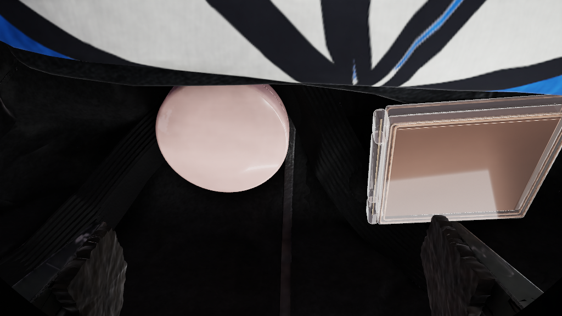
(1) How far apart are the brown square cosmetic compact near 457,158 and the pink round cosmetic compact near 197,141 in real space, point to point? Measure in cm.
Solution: 10.6 cm
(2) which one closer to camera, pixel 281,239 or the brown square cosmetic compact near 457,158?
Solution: the brown square cosmetic compact near 457,158
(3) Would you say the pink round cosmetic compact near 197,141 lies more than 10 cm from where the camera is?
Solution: yes
